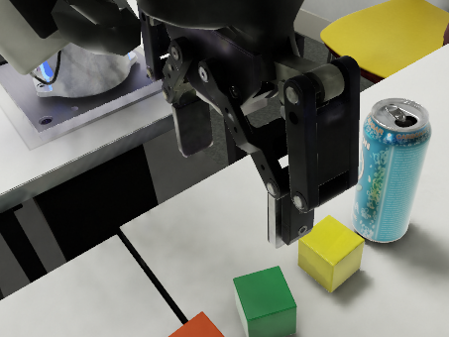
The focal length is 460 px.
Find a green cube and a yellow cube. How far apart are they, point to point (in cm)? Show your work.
Green cube: at (262, 316), depth ≈ 43.0 cm
Yellow cube: at (323, 245), depth ≈ 48.5 cm
Offset across the image ≈ 8.9 cm
Depth offset = 48.5 - 43.0 = 5.5 cm
Straight-line distance = √(offset across the image² + depth offset²) = √(8.9² + 5.5²) = 10.5 cm
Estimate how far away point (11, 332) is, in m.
0.50
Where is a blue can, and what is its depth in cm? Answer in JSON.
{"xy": [389, 157], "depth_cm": 45.2}
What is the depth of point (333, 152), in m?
0.17
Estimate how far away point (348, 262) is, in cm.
48.6
